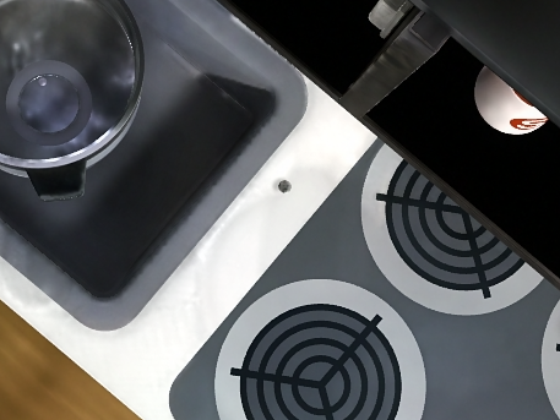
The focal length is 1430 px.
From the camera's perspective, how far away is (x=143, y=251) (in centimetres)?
84.4

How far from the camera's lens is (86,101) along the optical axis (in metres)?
0.862

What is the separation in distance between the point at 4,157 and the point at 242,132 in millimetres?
150

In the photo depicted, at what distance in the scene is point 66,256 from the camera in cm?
85.3

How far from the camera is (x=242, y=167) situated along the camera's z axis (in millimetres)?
796

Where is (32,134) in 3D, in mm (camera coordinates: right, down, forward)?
(-149, -46, 856)

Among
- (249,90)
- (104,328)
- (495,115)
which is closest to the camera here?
(495,115)

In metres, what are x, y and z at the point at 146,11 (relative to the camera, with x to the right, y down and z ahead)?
(-0.080, -0.118, 0.851)

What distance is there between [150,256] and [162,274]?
0.49 inches

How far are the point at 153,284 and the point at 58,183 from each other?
0.081 m

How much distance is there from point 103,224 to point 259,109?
11.6 cm

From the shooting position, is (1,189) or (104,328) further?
(1,189)

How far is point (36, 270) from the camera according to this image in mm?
778

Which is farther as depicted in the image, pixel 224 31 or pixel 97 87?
pixel 97 87

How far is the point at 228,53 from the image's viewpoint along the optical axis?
0.812 m

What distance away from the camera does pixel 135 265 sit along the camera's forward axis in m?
0.824

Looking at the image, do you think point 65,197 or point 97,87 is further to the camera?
point 97,87

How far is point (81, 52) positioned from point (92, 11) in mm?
26

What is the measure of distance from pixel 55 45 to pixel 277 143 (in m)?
0.161

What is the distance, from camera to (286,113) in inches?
31.59

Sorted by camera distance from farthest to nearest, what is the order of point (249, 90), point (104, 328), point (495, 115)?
point (249, 90) > point (104, 328) > point (495, 115)

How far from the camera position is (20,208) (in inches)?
33.58

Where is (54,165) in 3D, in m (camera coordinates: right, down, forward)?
(-0.126, -0.025, 0.799)
